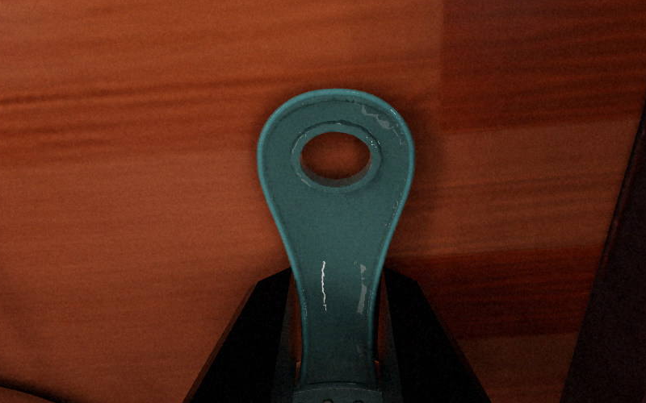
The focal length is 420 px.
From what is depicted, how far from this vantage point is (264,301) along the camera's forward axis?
8.3 centimetres

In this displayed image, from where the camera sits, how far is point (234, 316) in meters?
0.082

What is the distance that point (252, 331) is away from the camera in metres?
0.076

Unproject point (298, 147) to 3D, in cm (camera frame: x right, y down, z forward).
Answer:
(-0.5, -1.0, 7.9)

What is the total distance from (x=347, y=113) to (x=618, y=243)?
72 mm

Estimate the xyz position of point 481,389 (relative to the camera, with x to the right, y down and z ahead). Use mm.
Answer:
(25, 30, 66)

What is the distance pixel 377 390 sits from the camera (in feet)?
0.320

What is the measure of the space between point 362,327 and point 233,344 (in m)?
0.031

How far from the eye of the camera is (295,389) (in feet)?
0.323

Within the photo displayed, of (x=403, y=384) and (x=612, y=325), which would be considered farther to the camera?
(x=612, y=325)

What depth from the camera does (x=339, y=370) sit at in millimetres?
97

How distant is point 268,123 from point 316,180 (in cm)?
1.4

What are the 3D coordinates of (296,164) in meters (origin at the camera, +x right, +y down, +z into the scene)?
(-0.005, -0.007, 0.081)

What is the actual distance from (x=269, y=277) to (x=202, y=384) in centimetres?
2.8

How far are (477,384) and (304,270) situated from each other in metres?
0.040

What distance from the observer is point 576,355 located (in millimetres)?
121

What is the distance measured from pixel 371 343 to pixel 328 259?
0.021 metres

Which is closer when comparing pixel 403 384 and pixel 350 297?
pixel 403 384

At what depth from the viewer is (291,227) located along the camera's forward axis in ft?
0.285

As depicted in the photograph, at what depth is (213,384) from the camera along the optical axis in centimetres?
6.6
